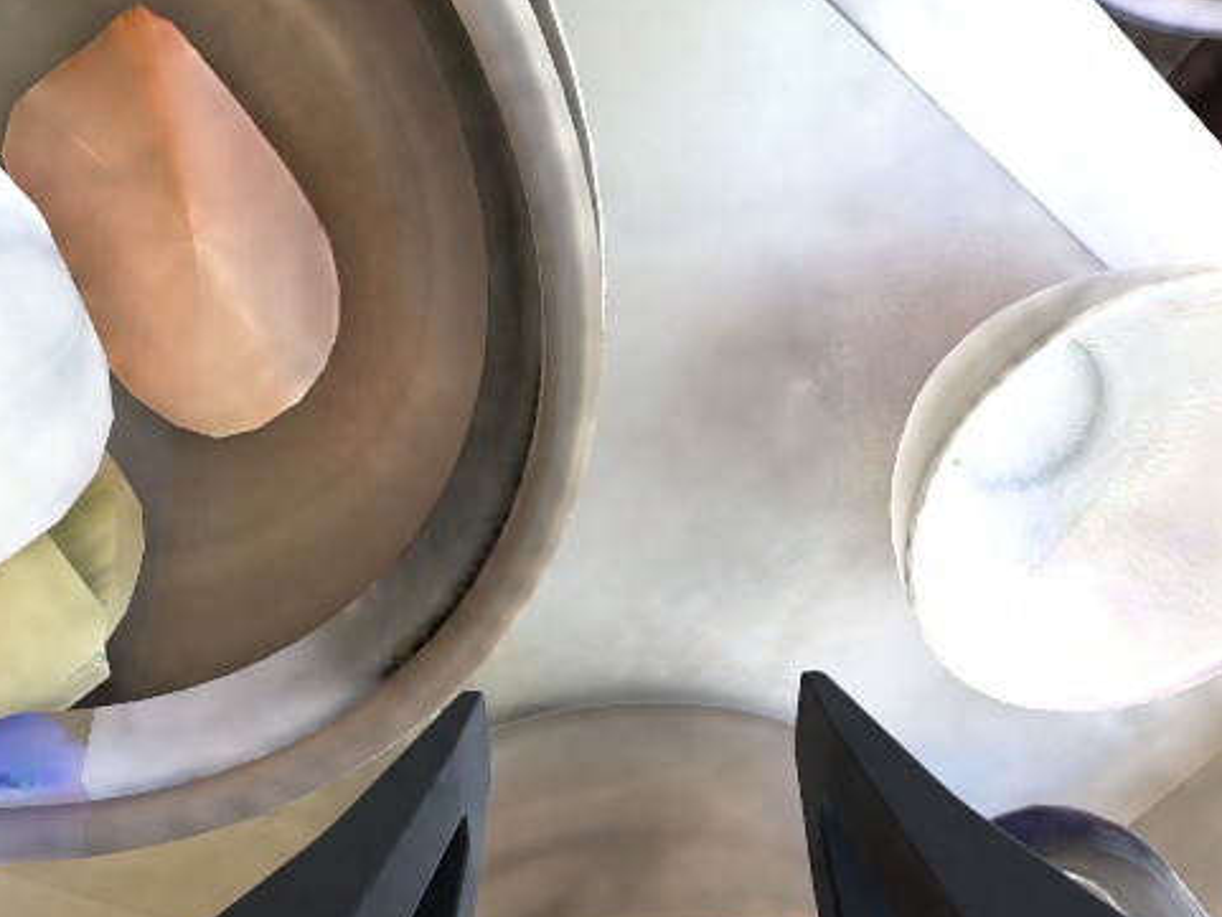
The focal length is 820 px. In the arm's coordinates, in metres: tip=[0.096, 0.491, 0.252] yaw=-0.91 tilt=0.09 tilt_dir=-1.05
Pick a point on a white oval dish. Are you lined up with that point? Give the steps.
White oval dish: at (1175, 433)
Where the gripper would land: (593, 332)
Offset right in the picture ≈ 0.185 m
Offset up in the picture ≈ -0.035 m
Picture right, in the arm's axes = (cos(yaw), sin(yaw)) = (cos(-0.91), sin(-0.91)) = (0.614, -0.790)
Picture up, in the arm's axes = (-sin(yaw), cos(yaw)) = (0.790, 0.614)
Move = offset right × picture right + offset up × picture up = 0.185 × (0.614, -0.790) + (-0.035) × (0.790, 0.614) = (0.086, -0.168) m
Target = tip + move = (0.096, 0.491) + (0.086, -0.168) = (0.182, 0.323) m
Length of the move = √(0.086² + (-0.168)²) = 0.189 m
Lined up (within 0.02 m)? 0.189 ≥ 0.02, so no
